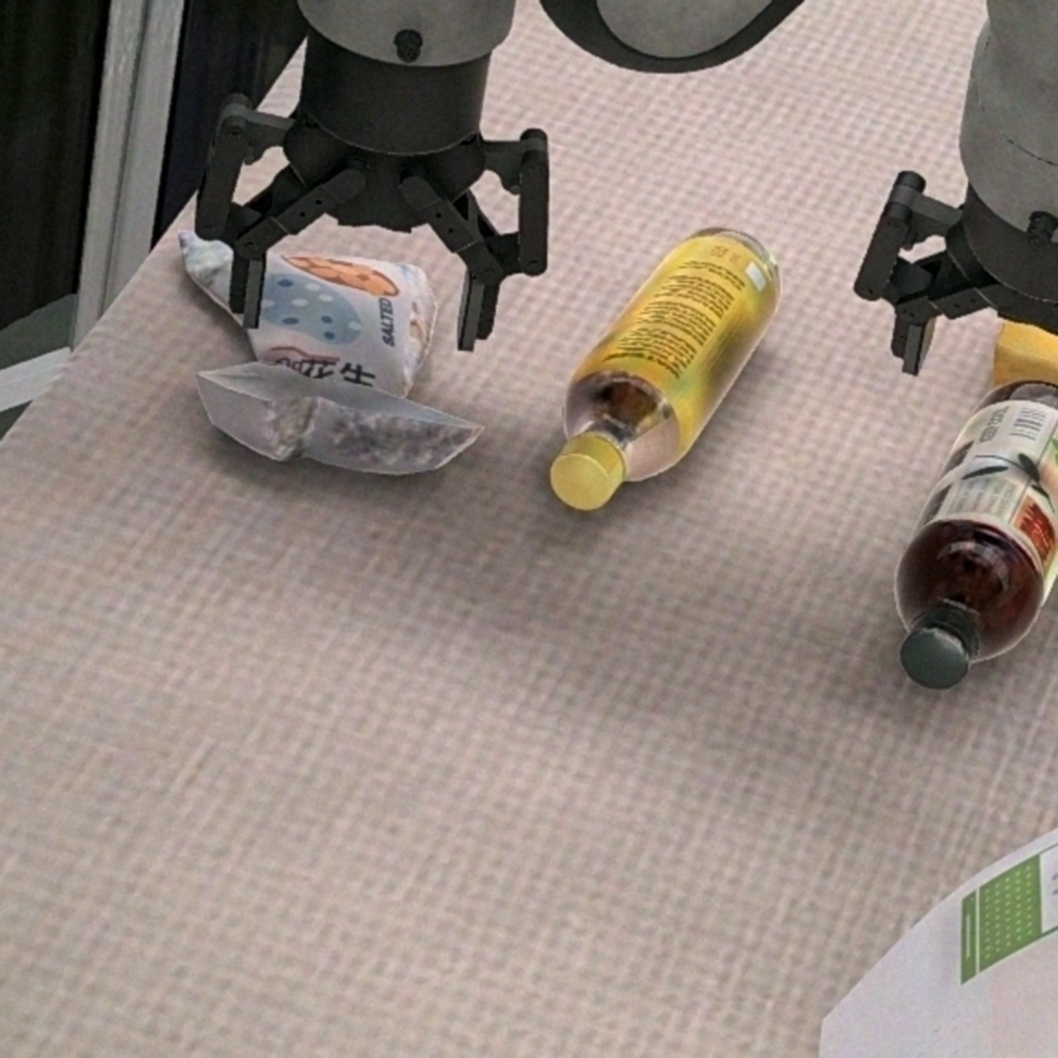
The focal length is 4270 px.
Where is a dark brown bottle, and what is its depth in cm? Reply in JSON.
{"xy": [1007, 539], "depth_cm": 175.9}
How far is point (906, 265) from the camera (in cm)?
171.0
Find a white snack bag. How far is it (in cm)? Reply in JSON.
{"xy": [322, 406], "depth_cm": 178.1}
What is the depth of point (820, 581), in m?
1.813
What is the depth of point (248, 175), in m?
1.988
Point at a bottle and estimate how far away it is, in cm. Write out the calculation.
Location: (700, 292)
Opposite edges: (622, 310), (729, 388)
Size in the image = √((729 − 622)² + (388 − 310)²) = 132 px
Actual size ≈ 5.7 cm
Distance = focal length × actual size ÷ size in the image = 4270 × 5.7 ÷ 132 = 184.4 cm
